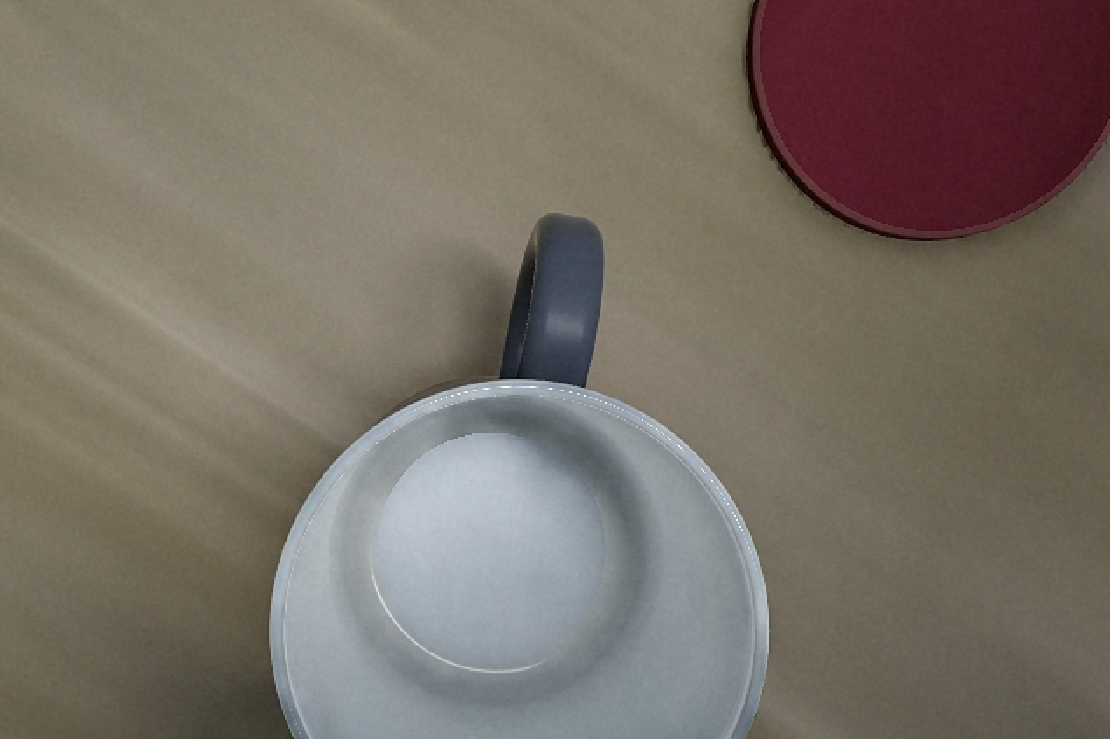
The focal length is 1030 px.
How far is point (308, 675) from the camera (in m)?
0.182
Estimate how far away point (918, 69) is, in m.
0.252
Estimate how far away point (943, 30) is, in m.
0.251
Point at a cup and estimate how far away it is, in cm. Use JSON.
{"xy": [600, 678], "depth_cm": 23.7}
